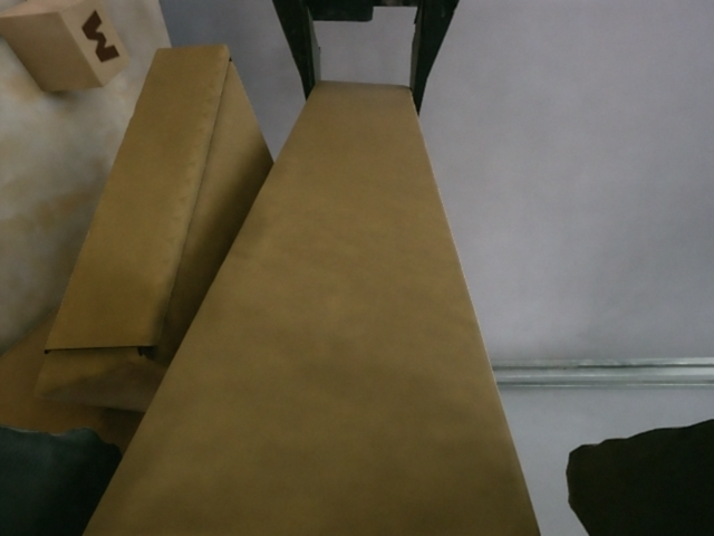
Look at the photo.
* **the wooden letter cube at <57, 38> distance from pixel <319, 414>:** 0.192 m
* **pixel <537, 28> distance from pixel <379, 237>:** 0.328 m
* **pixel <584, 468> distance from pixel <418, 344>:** 0.038 m
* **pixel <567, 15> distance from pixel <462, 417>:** 0.381 m
